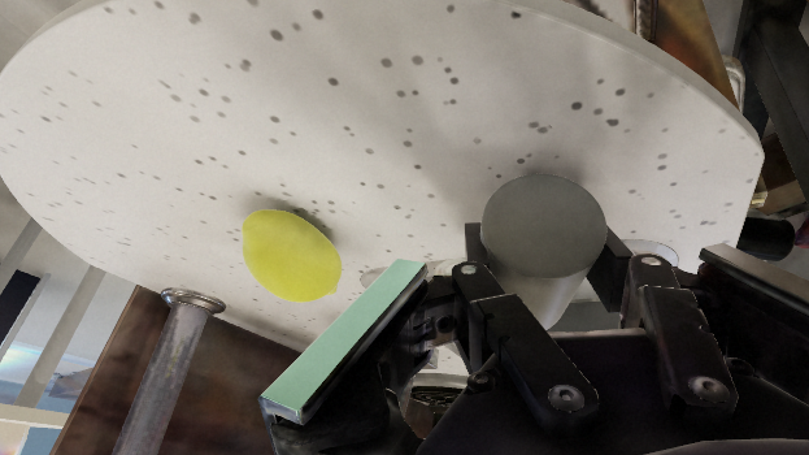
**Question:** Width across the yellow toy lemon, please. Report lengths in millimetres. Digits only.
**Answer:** 37

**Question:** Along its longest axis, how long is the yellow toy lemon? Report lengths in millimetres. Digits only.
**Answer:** 54

